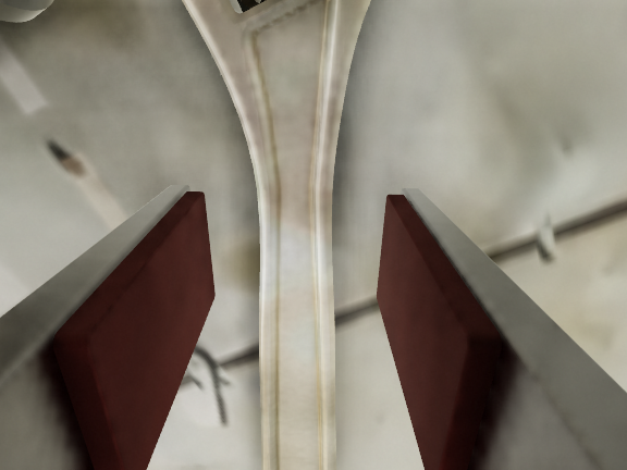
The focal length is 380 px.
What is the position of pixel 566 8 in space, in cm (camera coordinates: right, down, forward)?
(4.8, -4.3, 7.2)

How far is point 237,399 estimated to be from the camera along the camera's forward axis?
0.377 feet

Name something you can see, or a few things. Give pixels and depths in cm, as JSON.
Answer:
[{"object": "silver adjustable wrench", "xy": [281, 82], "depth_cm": 6.8}]

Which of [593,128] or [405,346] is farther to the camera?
[593,128]

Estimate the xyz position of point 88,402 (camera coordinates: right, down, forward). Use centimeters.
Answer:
(-2.1, 1.6, 3.7)

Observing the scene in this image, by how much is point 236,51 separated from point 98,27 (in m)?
0.030

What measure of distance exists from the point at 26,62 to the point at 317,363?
0.091 meters

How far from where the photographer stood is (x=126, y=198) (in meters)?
0.088

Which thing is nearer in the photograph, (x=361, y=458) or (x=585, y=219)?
(x=585, y=219)

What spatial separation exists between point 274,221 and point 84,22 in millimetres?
52

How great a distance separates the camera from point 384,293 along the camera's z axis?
72 mm

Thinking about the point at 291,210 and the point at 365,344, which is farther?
the point at 365,344

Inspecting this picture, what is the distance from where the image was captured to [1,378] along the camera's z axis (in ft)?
0.094

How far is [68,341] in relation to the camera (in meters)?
0.034

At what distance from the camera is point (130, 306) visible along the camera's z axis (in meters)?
0.042

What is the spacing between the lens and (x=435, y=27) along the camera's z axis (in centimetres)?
7.4

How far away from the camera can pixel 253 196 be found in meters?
0.088
